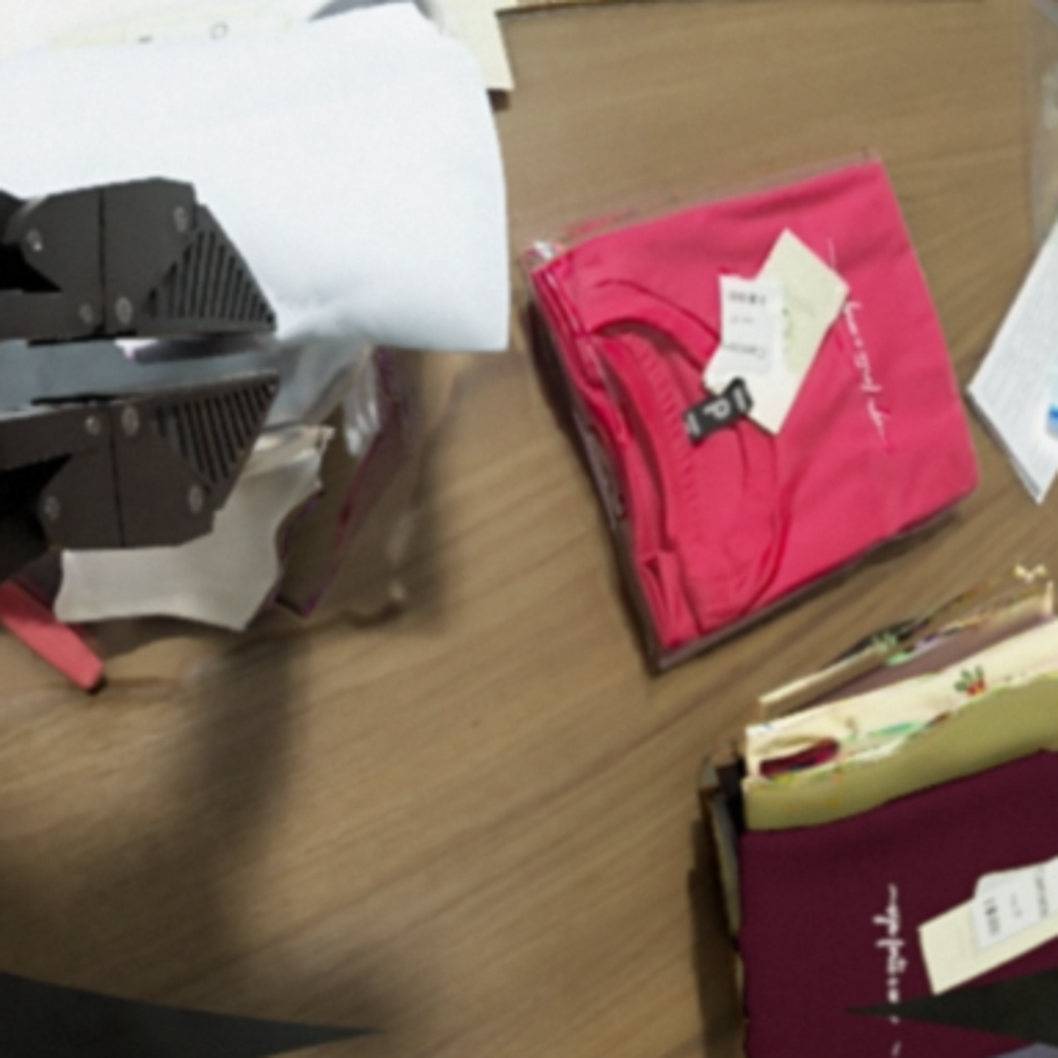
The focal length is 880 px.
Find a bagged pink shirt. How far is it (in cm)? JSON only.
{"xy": [796, 393], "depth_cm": 41.9}
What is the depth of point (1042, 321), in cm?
52.3
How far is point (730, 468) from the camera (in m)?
0.407
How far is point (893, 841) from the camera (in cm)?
34.3
